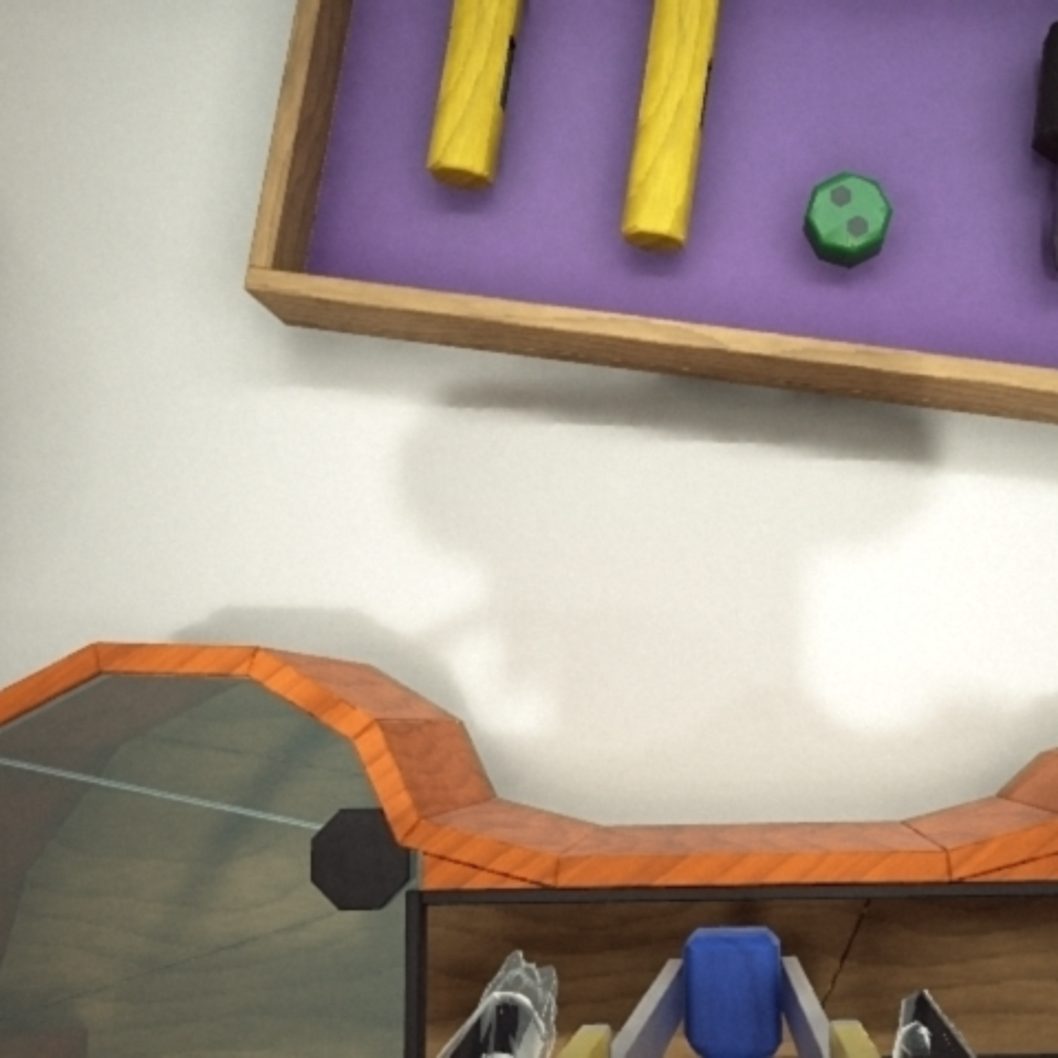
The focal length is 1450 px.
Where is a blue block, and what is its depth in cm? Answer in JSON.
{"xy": [715, 1021], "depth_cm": 16.1}
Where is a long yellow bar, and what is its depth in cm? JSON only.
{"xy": [668, 73], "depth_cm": 24.8}
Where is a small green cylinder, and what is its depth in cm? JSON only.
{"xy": [849, 221], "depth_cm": 24.6}
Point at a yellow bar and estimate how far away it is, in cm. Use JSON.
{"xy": [466, 71], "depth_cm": 24.9}
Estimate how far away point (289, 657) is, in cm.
20.0
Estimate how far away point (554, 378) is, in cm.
26.0
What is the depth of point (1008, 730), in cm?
24.9
